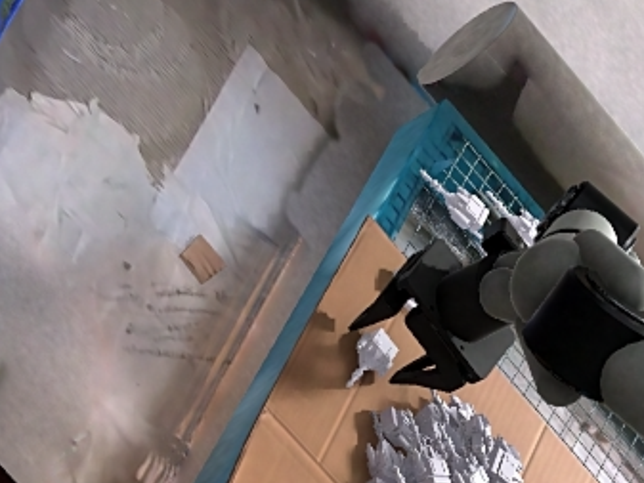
Q: Does the spot at <539, 245> or the spot at <608, 144> sit farther from the camera?
A: The spot at <608, 144>, by depth.
Q: Tell me how far it is between the spot at <539, 245> and the spot at <335, 365>.
A: About 1.3 feet, straight-line.
Q: Not the pixel distance, the real one: how far is the spot at <534, 470> from the spot at <442, 422>?
A: Just about 0.5 feet.
Q: How far is the spot at <461, 199> from me, looking through this camera?
A: Maybe 14.3 feet.
Q: Estimate the camera's range to the spot at <532, 426>.
A: Roughly 14.2 feet.
Q: how far is it the spot at <608, 144> to the spot at <461, 199>
A: Just about 0.6 feet.
Q: Tell me the distance from the viewpoint to the spot at <442, 422>.
A: Maybe 13.7 feet.
